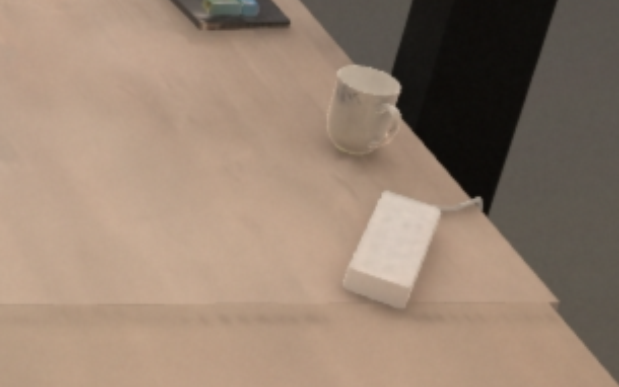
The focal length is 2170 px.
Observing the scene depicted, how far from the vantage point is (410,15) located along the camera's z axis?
136.73 inches

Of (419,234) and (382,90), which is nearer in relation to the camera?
(419,234)

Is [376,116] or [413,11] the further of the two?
[413,11]

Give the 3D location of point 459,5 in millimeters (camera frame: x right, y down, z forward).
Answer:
(230, -289, 3342)

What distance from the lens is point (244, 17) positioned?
3.18 m

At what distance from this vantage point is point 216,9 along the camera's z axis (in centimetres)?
315.5

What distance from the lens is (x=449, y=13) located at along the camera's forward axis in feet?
11.01

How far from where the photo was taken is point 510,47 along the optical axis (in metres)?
3.41

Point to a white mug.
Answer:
[352, 104]

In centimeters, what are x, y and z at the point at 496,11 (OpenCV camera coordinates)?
(28.8, -28.2, 336.9)

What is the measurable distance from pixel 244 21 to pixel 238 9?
2.1 cm

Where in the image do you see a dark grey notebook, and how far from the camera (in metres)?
(191,5), 3.174 metres

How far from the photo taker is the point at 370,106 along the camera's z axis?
283.5cm

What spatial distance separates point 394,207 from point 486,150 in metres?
0.81

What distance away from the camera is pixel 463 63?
3.40 meters

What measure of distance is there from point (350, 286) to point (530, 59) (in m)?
0.99

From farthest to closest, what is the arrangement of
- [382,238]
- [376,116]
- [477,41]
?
[477,41] → [376,116] → [382,238]

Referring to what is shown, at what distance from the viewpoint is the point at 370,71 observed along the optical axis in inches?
114.30

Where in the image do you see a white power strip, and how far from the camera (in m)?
[386,280], 2.534 m

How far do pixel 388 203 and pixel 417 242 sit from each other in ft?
0.32
